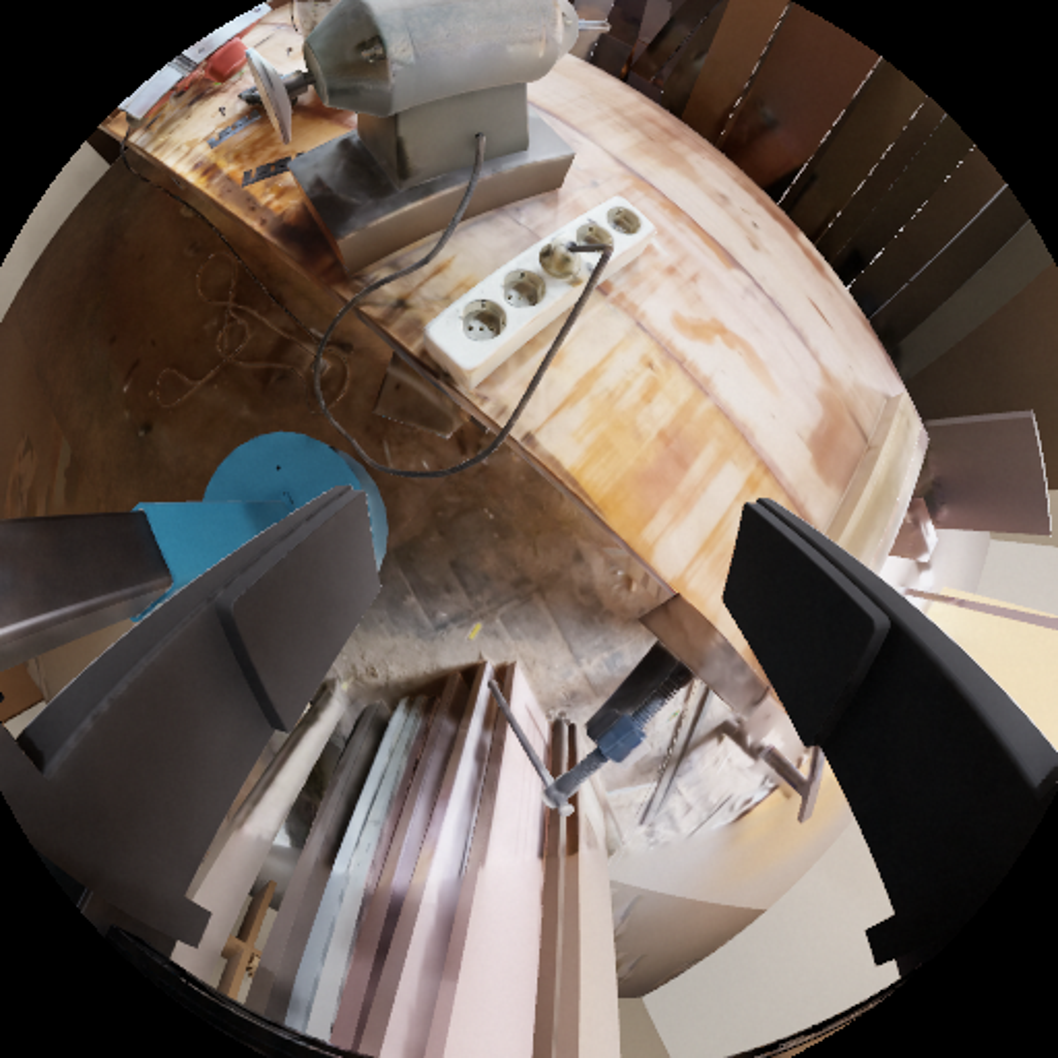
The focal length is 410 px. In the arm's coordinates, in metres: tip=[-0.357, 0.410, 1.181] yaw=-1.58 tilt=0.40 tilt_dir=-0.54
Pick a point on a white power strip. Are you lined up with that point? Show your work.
White power strip: pixel (488, 315)
Going straight down, the gripper lands at: (465, 504)
Error right in the image ≈ -0.001 m
Error up in the image ≈ 0.174 m
Image right, in the arm's axes = (cos(yaw), sin(yaw)) = (cos(-1.58), sin(-1.58)) = (-0.009, -1.000)
Image up, in the arm's axes = (-sin(yaw), cos(yaw)) = (1.000, -0.009)
Move = error right × image right + error up × image up = -0.001 × (-0.009, -1.000) + 0.174 × (1.000, -0.009) = (0.174, -0.001) m
Target = tip + move = (-0.357, 0.410) + (0.174, -0.001) = (-0.183, 0.409) m
Length of the move = √(0.174² + (-0.001)²) = 0.174 m
Lined up (within 0.02 m)? 0.174 ≥ 0.02, so no
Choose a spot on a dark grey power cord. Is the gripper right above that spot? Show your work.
Dark grey power cord: pixel (437, 249)
Going straight down, the gripper lands at: (465, 504)
Error right in the image ≈ -0.049 m
Error up in the image ≈ 0.218 m
Image right, in the arm's axes = (cos(yaw), sin(yaw)) = (cos(-1.58), sin(-1.58)) = (-0.009, -1.000)
Image up, in the arm's axes = (-sin(yaw), cos(yaw)) = (1.000, -0.009)
Move = error right × image right + error up × image up = -0.049 × (-0.009, -1.000) + 0.218 × (1.000, -0.009) = (0.218, 0.047) m
Target = tip + move = (-0.357, 0.410) + (0.218, 0.047) = (-0.139, 0.457) m
Length of the move = √(0.218² + 0.047²) = 0.223 m
Lined up (within 0.02 m)? 0.223 ≥ 0.02, so no
